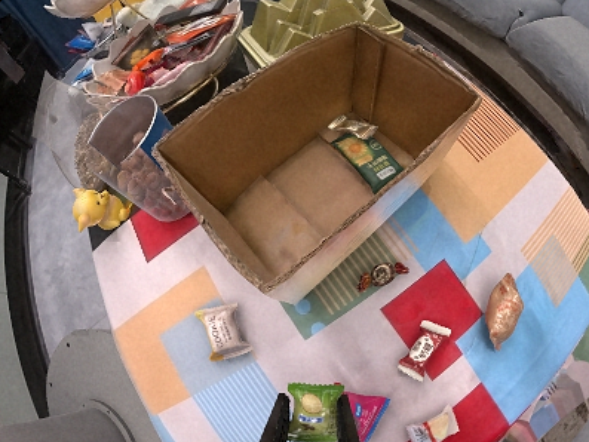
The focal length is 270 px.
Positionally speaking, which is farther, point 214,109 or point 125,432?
point 125,432

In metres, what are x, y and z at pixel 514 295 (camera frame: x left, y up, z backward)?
(-0.232, -0.079, -0.215)

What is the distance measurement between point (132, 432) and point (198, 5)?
2.594ft

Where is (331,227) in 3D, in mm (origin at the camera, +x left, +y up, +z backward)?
(-42, -7, -305)

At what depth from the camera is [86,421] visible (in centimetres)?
30.7

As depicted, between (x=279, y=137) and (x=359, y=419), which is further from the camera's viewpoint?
(x=279, y=137)

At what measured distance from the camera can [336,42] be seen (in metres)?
0.230

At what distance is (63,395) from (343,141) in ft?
2.688

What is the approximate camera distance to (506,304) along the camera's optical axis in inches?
8.46

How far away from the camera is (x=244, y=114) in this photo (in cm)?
23.6

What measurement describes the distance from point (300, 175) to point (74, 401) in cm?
70.8

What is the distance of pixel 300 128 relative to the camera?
0.312m

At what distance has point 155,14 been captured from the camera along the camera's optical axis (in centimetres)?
46.7

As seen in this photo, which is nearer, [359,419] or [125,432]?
[359,419]

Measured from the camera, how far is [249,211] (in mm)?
321

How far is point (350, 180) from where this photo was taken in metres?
0.321

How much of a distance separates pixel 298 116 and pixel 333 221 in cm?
12.6
